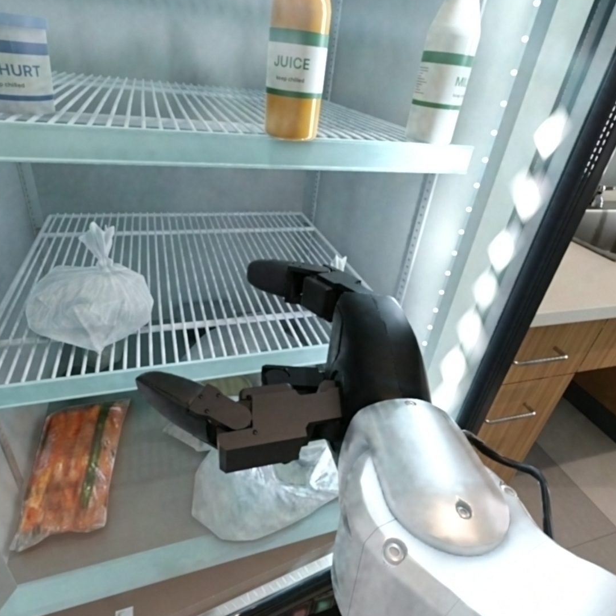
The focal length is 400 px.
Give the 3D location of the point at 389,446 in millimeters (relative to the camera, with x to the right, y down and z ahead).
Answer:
(26, 45, 133)

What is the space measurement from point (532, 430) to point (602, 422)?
1029mm

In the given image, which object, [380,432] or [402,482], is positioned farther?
[380,432]

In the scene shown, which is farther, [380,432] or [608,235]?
[608,235]

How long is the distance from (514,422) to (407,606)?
91.5 cm

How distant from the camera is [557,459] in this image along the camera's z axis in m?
1.539

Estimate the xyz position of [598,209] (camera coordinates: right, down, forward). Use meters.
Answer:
(0.925, -0.315, 1.281)

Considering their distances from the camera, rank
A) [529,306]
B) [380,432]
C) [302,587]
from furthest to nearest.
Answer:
[302,587] → [529,306] → [380,432]

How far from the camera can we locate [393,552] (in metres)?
0.109

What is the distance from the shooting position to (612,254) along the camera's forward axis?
937 mm

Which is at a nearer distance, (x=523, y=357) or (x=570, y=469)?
(x=523, y=357)

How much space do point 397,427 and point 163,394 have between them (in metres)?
0.097

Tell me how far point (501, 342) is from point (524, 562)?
0.422m

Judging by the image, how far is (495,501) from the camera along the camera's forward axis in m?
0.117

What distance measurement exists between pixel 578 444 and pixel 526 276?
154.2 cm

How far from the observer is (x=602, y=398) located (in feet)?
5.480

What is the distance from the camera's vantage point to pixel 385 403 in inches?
6.00

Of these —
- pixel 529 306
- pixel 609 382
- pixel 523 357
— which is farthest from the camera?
pixel 609 382

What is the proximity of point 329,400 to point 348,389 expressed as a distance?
0.012 m

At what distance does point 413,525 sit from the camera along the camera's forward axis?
11.1 centimetres

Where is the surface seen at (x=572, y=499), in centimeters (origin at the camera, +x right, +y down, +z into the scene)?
(89.2, 64.7, 140.0)

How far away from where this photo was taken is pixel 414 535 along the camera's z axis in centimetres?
11.1

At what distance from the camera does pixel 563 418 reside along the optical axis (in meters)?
1.724
